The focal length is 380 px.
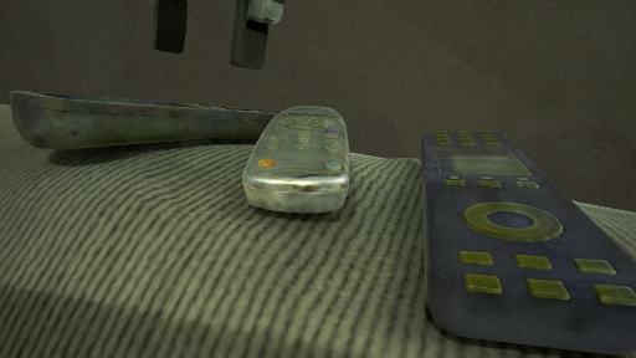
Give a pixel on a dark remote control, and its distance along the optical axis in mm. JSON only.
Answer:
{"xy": [569, 277], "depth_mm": 94}

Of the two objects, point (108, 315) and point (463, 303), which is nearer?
point (463, 303)

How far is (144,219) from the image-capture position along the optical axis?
15.8 cm

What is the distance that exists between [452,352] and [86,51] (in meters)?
1.114

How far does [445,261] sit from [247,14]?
0.176 metres

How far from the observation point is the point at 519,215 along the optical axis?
0.426ft

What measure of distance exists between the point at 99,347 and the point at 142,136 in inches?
4.44

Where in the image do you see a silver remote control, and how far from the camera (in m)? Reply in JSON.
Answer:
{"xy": [316, 139], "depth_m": 0.192}

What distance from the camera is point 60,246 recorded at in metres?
0.157

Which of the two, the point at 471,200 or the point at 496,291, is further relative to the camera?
the point at 471,200

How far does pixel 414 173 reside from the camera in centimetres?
24.4

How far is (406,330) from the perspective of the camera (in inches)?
4.34

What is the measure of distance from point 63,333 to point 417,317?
0.121m

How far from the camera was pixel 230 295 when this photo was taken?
127 mm

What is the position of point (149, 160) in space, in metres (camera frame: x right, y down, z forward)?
(-0.088, -0.009, 0.201)

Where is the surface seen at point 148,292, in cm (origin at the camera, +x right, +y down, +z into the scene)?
(-5.9, 4.0, 13.5)

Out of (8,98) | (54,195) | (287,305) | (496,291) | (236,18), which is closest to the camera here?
(496,291)

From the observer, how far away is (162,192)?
0.577 feet

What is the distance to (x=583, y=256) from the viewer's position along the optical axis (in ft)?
0.337
